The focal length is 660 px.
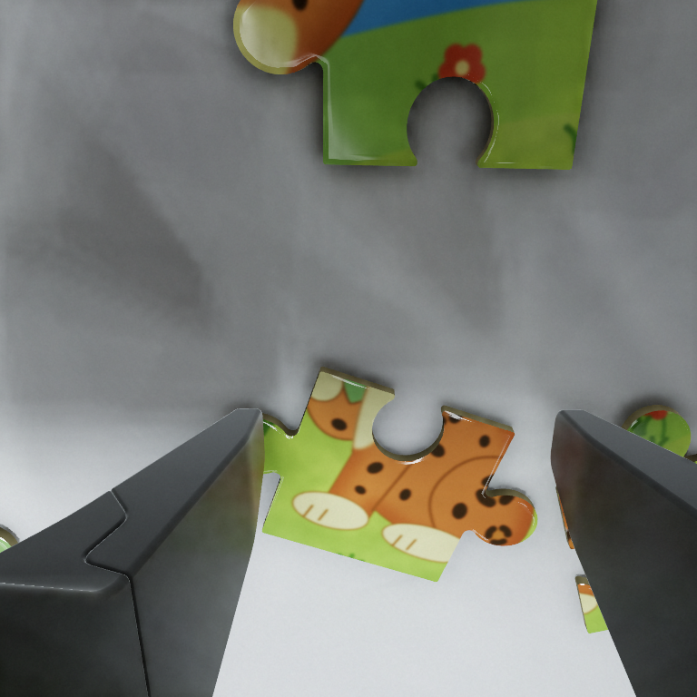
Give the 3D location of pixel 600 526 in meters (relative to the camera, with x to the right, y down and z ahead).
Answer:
(0.035, 0.025, 0.091)

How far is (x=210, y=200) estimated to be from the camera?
4.48 inches

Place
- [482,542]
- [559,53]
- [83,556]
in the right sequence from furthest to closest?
1. [482,542]
2. [559,53]
3. [83,556]

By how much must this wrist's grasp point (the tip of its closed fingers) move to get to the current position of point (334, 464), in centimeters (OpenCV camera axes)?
(-1.3, 0.8, 2.1)

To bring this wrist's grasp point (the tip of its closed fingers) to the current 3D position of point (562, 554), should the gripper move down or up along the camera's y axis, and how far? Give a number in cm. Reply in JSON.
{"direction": "down", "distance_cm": 3.0}

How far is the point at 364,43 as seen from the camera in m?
0.101

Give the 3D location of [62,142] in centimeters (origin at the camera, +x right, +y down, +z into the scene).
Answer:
(-4.8, -3.4, 11.0)

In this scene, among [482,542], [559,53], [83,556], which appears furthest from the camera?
[482,542]

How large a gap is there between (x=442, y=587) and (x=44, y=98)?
0.409 ft

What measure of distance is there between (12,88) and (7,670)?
9.6cm

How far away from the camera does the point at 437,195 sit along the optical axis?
0.113 meters

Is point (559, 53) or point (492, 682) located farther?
point (492, 682)

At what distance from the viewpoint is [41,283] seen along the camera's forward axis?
12.1 centimetres

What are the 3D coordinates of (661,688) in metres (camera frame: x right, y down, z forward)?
(0.037, 0.040, 0.078)

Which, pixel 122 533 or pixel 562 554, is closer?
pixel 122 533

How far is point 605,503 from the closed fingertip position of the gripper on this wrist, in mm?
33

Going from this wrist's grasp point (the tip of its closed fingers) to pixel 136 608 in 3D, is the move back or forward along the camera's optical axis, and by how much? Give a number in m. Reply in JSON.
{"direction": "back", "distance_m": 0.051}

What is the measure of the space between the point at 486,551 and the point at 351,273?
0.228ft

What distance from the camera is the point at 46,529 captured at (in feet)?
0.217

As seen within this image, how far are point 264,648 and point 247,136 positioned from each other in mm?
116

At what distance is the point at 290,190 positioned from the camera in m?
0.113

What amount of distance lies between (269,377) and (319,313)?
0.055 ft

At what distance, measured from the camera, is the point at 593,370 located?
0.412ft

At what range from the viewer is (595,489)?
0.092 meters

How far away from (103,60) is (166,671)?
9.0 cm

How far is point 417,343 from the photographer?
0.407 ft

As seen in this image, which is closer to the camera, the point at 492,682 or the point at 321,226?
the point at 321,226
